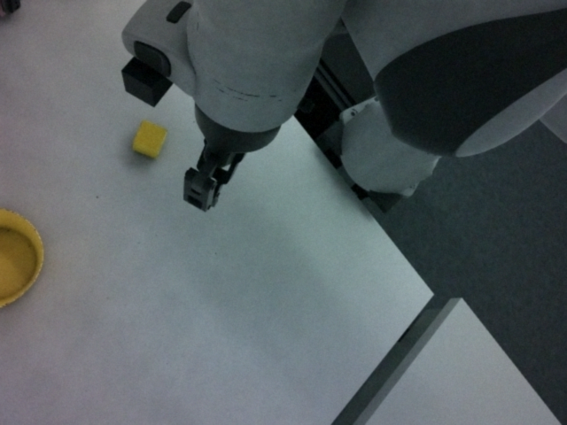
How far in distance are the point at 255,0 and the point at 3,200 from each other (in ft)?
1.589

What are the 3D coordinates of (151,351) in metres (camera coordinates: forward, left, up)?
(0.546, 0.174, -0.183)

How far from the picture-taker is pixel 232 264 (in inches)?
24.12

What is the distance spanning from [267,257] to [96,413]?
0.980 ft

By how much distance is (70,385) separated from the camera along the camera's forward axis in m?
0.505

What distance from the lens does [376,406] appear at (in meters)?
0.639

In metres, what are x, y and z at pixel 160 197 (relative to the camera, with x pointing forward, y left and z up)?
(0.598, 0.177, 0.022)

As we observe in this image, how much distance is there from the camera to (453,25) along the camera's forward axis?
19.4cm

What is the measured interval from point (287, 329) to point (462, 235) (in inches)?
54.92

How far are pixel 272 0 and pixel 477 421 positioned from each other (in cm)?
74.7

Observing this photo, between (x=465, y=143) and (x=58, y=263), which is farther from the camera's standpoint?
(x=58, y=263)

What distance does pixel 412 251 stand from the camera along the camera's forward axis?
5.482 ft

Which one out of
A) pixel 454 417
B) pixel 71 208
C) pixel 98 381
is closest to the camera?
pixel 98 381

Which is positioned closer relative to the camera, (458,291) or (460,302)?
(460,302)

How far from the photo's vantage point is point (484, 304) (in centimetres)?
174.2

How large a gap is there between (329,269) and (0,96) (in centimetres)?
52.7

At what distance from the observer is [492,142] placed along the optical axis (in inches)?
8.69

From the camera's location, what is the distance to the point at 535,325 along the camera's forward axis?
181.8 centimetres

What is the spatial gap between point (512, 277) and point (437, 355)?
1.369 metres

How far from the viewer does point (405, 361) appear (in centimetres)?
69.0

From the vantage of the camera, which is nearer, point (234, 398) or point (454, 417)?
point (234, 398)

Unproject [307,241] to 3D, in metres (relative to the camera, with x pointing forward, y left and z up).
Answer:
(0.666, -0.039, -0.046)

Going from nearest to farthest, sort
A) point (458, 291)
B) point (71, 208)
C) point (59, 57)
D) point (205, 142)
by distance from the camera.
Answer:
point (205, 142)
point (71, 208)
point (59, 57)
point (458, 291)
